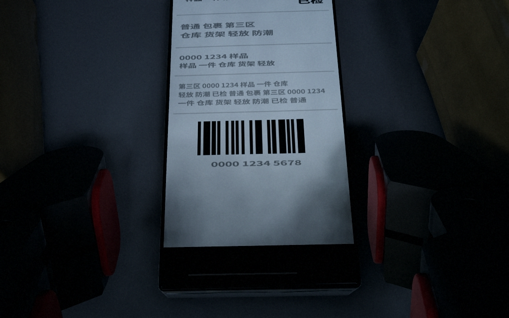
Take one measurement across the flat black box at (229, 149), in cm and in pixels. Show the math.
Actual size ~ 7.7 cm
Edge pixels: (163, 149), (348, 149)
Size in pixels = 348 - 163 = 185 px
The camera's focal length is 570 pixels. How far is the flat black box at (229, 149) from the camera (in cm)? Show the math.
Depth = focal length * actual size / size in pixels = 570 * 7.7 / 185 = 23.7 cm
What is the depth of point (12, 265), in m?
0.140
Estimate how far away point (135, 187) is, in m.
0.259
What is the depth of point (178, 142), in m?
0.239
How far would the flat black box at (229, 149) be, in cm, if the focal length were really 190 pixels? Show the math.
Depth = focal length * actual size / size in pixels = 190 * 7.7 / 185 = 7.9 cm
